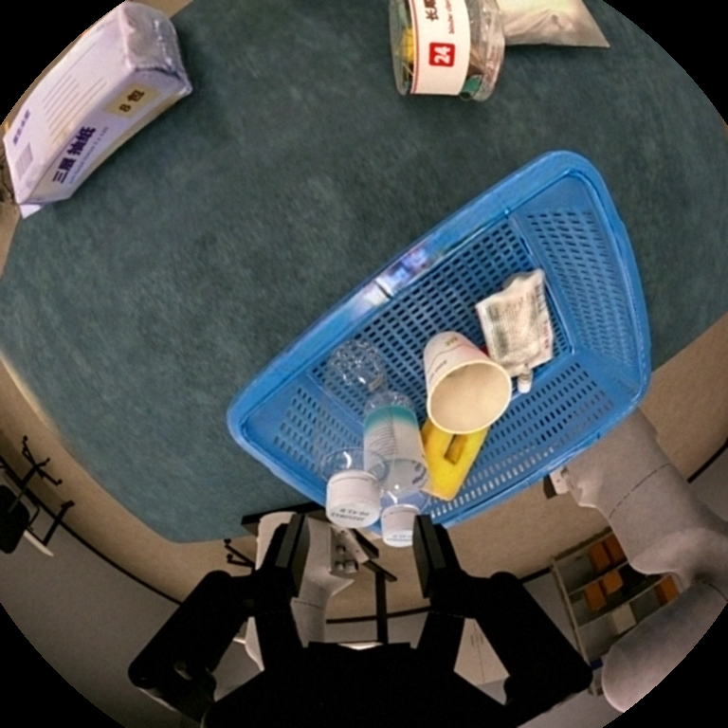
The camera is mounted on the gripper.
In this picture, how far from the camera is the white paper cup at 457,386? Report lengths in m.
Roughly 0.291 meters
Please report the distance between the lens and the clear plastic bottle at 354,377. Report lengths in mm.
Roughly 221 millimeters
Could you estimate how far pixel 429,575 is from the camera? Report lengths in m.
Roughly 0.094 meters
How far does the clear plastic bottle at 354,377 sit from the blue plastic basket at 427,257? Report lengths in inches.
Roughly 4.1 inches
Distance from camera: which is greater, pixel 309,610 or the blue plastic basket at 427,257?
Pixel 309,610
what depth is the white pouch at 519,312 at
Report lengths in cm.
Roughly 24.5 centimeters
